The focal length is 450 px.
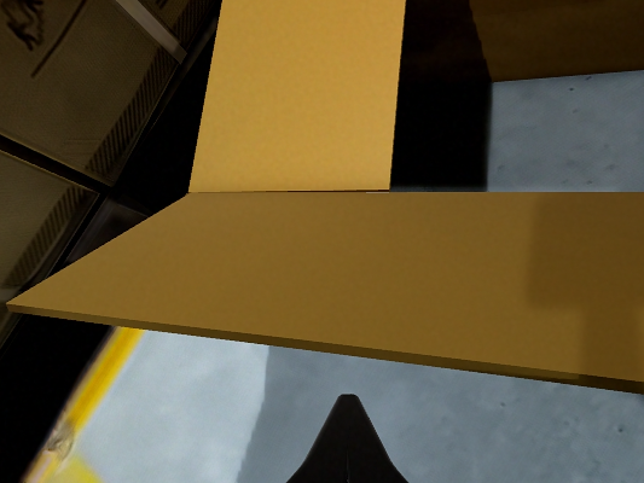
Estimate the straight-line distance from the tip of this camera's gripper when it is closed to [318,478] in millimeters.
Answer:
42

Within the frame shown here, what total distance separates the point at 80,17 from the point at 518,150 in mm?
503

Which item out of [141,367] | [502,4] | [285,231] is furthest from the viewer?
[141,367]

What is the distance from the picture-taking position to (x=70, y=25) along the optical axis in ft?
1.383

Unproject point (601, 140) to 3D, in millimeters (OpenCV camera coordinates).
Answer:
(324, -117, 531)

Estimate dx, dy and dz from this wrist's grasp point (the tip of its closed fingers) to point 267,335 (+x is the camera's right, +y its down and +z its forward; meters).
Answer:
(-0.024, -0.012, 0.034)

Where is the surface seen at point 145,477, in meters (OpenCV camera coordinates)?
(-0.244, 0.326, 0.613)

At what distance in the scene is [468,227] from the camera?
7.84 inches

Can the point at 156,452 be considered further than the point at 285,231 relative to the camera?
Yes

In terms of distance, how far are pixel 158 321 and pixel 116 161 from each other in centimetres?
44.2

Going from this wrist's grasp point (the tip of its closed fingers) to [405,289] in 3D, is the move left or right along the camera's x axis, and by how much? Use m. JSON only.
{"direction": "right", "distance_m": 0.023}

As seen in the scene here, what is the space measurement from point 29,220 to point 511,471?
0.595 meters

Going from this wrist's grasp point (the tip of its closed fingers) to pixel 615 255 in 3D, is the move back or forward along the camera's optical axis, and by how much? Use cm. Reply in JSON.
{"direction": "forward", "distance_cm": 5.4}

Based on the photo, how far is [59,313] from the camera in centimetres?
17.5

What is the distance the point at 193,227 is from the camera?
0.237m

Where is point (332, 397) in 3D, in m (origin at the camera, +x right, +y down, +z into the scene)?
(0.013, 0.195, 0.559)

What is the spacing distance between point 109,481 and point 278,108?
609 millimetres

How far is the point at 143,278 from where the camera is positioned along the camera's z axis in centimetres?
19.1

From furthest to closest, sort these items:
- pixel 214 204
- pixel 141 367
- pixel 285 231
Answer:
pixel 141 367 > pixel 214 204 > pixel 285 231

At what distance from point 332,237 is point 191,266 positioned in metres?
0.065

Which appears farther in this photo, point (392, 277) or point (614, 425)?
point (614, 425)

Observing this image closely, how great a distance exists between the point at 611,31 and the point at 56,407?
2.911ft

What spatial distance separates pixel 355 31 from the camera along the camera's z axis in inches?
11.40

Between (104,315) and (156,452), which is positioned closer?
(104,315)

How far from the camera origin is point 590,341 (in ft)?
0.415

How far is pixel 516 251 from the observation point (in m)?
0.175

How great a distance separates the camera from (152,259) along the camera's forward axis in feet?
0.680
